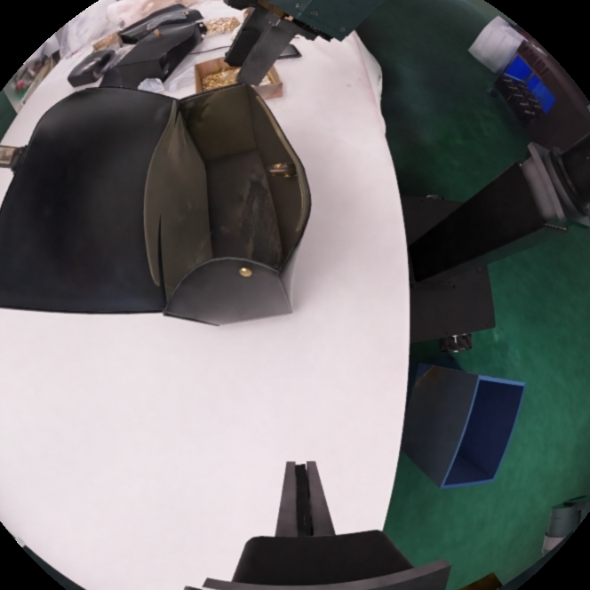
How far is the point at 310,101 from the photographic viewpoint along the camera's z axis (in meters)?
0.35

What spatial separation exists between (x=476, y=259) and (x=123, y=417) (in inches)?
30.35

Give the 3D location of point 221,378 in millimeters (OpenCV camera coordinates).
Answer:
(-88, 99, 280)

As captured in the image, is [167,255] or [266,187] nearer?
[167,255]

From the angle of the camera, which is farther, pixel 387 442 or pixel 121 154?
pixel 387 442

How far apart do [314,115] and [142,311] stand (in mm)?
393

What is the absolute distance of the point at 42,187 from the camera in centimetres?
9.9

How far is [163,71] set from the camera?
1.079ft

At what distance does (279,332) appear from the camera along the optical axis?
289 millimetres

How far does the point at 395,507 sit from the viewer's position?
907 mm

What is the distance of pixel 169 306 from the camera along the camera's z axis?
158mm

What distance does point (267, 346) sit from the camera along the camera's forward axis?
0.29 meters

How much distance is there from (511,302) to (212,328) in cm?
159.6

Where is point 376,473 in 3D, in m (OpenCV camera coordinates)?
(0.111, 0.238, 0.263)

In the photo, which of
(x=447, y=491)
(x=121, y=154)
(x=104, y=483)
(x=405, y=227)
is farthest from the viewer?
(x=447, y=491)

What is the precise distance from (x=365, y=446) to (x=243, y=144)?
0.43m

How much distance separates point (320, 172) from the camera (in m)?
0.32
